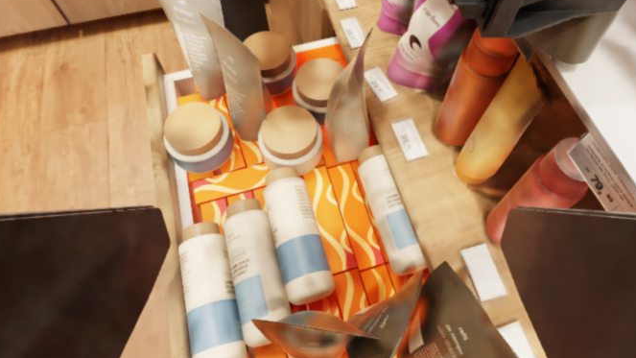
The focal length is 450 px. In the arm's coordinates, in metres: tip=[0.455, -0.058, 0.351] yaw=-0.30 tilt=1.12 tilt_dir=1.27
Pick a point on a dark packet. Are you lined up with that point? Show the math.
Dark packet: pixel (377, 322)
Spot straight below the gripper: (336, 345)
Error right in the picture ≈ 0.036 m
Error up in the picture ≈ 0.018 m
Picture right, in the arm's axes = (cos(yaw), sin(yaw)) = (cos(-0.30), sin(-0.30)) = (0.955, -0.296)
Picture up, in the arm's axes = (-sin(yaw), cos(yaw)) = (0.296, 0.955)
Move = error right × picture right + error up × picture up = 0.036 × (0.955, -0.296) + 0.018 × (0.296, 0.955) = (0.040, 0.007) m
Goal = tip + move = (0.455, -0.058) + (0.040, 0.007) = (0.495, -0.051) m
Length of the move = √(0.040² + 0.007²) = 0.041 m
Lined up (within 0.02 m)? 0.041 ≥ 0.02, so no
